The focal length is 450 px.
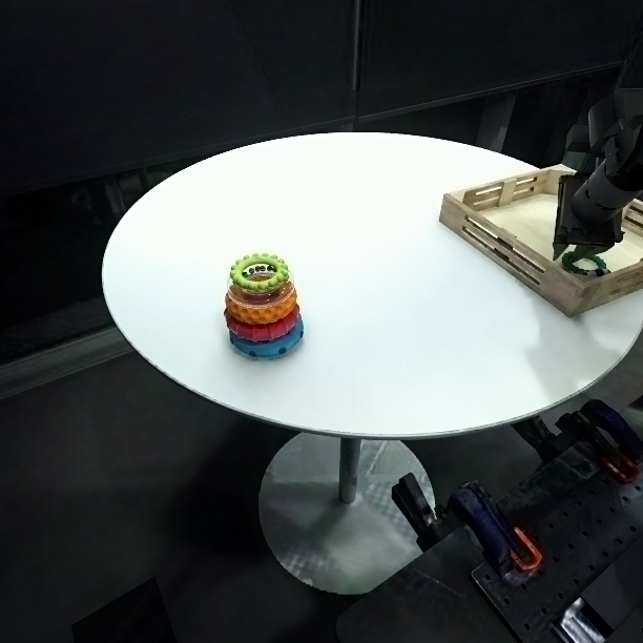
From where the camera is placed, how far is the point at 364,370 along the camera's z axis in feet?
1.819

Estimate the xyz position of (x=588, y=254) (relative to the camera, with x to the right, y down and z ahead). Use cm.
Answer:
(39.2, -9.8, 65.6)

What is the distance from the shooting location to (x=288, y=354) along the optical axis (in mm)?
576

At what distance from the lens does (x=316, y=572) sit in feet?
4.429

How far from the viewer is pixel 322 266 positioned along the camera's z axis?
719mm

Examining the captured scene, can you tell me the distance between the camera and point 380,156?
1043mm

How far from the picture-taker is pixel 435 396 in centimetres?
52.3

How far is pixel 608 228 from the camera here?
23.82 inches

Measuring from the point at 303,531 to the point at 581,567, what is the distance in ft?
3.609

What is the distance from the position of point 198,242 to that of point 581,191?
0.586 meters

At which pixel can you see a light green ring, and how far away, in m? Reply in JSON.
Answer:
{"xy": [255, 286], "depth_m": 0.505}

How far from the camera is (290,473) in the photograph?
1589 millimetres

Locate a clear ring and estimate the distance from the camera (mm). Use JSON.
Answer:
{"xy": [274, 299], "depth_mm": 514}

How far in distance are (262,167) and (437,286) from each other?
535 millimetres

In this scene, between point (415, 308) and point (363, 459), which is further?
point (363, 459)

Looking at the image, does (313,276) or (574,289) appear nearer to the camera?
(574,289)

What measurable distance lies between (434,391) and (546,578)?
22.0 cm

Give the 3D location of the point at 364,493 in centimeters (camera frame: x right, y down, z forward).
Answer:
(14.5, 58.5, 153.0)
